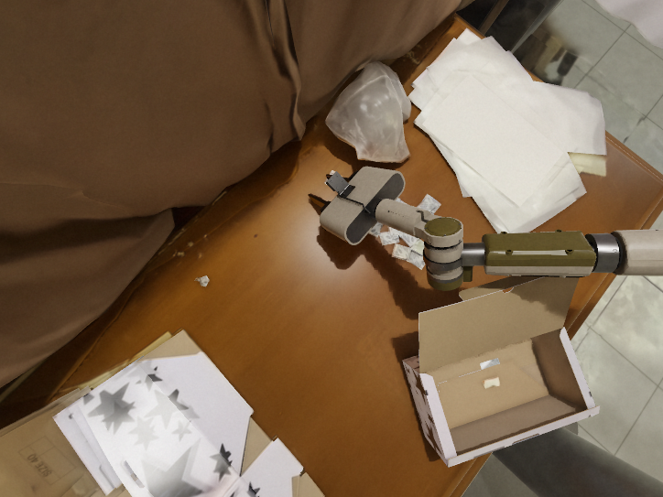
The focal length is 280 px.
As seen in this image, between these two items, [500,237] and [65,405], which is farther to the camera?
[65,405]

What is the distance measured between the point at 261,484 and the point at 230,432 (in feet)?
0.35

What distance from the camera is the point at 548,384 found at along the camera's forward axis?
57.2 centimetres

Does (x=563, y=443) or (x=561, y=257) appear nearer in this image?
(x=561, y=257)

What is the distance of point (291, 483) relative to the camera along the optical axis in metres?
0.52

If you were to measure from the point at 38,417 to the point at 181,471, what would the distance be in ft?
0.82

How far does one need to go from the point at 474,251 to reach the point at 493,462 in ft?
3.05

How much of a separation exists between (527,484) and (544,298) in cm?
47.7

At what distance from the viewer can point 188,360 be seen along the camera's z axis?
0.55 metres

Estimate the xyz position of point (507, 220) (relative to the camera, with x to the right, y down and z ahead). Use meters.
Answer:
(0.396, -0.065, 0.624)

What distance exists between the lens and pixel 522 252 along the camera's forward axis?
0.34 m

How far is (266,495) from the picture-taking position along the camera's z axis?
1.672 ft

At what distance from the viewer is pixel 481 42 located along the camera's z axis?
686 millimetres

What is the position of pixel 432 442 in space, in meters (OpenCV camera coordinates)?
(0.182, 0.345, 0.505)

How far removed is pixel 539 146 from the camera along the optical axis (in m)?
0.64

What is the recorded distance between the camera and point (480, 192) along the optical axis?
0.63 m

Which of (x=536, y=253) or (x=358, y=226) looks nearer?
(x=536, y=253)
